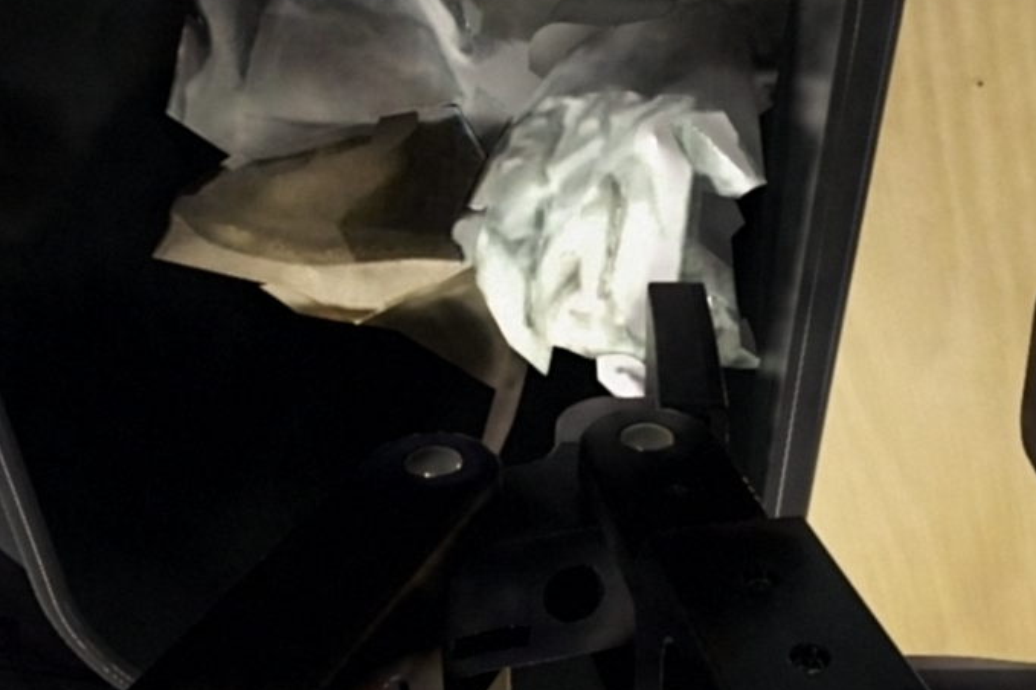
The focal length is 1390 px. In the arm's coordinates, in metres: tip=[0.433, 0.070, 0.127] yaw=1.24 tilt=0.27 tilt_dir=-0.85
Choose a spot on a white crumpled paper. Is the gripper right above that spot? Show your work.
White crumpled paper: pixel (643, 150)
Spot straight below the gripper: (859, 38)
Gap right in the picture ≈ -0.030 m
Gap up in the picture ≈ 0.002 m
Picture right, in the arm's axes = (cos(yaw), sin(yaw)) = (cos(1.24), sin(1.24)) = (0.325, 0.946)
Picture up, in the arm's axes = (-sin(yaw), cos(yaw)) = (-0.946, 0.325)
Move = gap right · picture right + gap up · picture up = -0.030 · (0.325, 0.946) + 0.002 · (-0.946, 0.325) = (-0.012, -0.028) m
Goal = tip + move = (0.433, 0.070) + (-0.012, -0.028) = (0.421, 0.042) m
Distance to move = √((-0.012)² + (-0.028)²) = 0.030 m
Lined up (within 0.02 m)? 0.030 ≥ 0.02, so no
